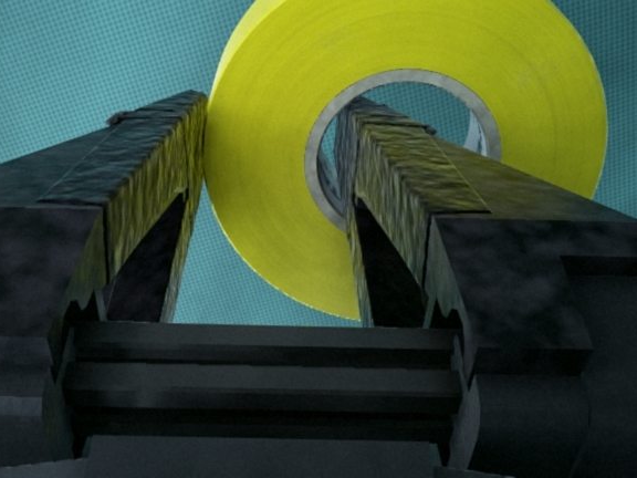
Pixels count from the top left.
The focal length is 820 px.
The estimated depth of pixel (577, 281) from the camera is 9 cm.
As the crow flies, pixel (18, 278) to pixel (0, 99) is 18 cm.
Seen from the camera, pixel (409, 464) lies at a depth of 6 cm.
From the viewpoint of this photo, pixel (171, 128) is 13 cm away.
Taking depth into account, pixel (171, 128) and pixel (323, 340) are 5 cm apart.
